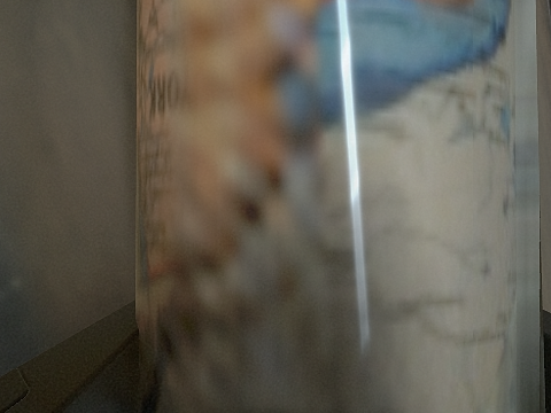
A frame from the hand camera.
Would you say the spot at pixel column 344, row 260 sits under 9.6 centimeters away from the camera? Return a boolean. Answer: true
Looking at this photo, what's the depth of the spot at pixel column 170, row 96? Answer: About 8.2 centimeters from the camera.
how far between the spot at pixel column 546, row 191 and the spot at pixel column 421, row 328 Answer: About 23.4 centimeters.
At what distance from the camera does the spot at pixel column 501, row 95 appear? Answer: 8.4 centimeters, roughly.
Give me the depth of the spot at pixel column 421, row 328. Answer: That's 7.4 centimeters.
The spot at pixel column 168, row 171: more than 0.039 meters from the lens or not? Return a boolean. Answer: true
